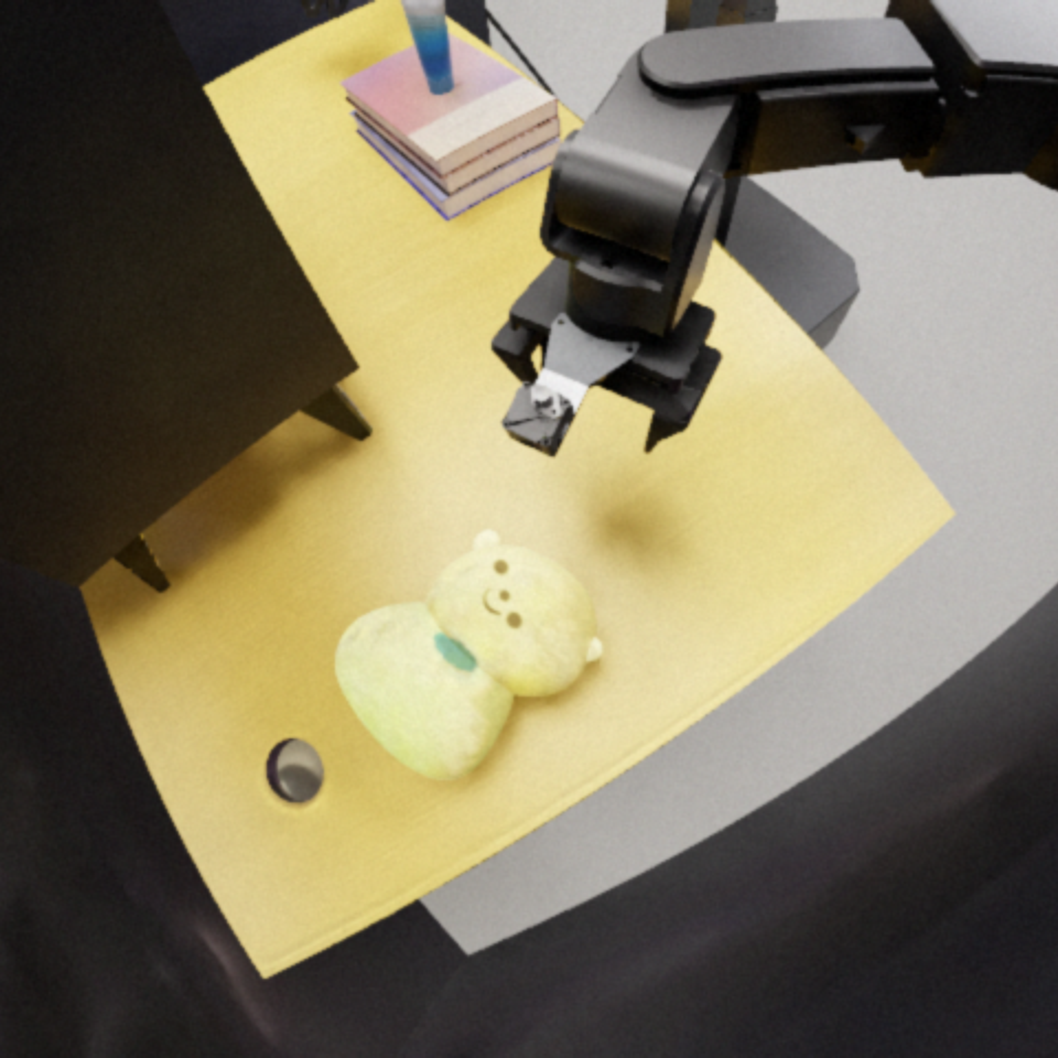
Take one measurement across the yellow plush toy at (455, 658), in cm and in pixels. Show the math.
Real size ~ 19.1 cm
Endpoints: (370, 733), (562, 566)
Size in pixels = sqrt((562 - 370)**2 + (733 - 566)**2) = 254 px
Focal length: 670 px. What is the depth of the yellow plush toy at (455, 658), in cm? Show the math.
Depth = focal length * real size / size in pixels = 670 * 19.1 / 254 = 50.4 cm
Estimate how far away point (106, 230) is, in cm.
26.2
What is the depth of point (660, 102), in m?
0.26
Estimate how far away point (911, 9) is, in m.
0.24
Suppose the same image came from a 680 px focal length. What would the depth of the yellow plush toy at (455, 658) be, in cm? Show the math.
Depth = focal length * real size / size in pixels = 680 * 19.1 / 254 = 51.1 cm
